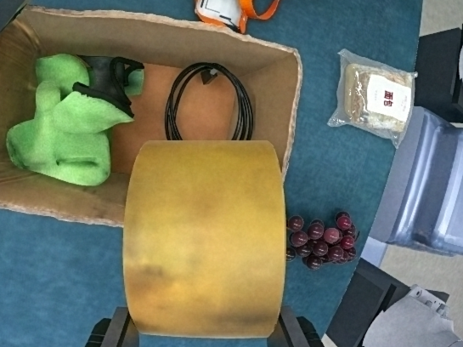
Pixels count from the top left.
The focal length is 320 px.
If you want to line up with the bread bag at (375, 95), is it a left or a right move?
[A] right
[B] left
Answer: A
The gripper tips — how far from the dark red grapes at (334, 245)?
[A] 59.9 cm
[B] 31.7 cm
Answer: B
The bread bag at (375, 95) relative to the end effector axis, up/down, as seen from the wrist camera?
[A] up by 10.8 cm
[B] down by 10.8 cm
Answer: A
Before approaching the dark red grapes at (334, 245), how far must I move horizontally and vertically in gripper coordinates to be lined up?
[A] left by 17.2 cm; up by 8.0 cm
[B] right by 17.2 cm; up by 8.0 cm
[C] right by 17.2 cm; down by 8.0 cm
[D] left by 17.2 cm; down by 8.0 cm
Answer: C
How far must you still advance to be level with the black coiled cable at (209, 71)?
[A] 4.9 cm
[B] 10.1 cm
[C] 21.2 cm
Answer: C
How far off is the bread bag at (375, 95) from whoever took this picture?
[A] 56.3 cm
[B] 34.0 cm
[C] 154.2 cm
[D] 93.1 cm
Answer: B
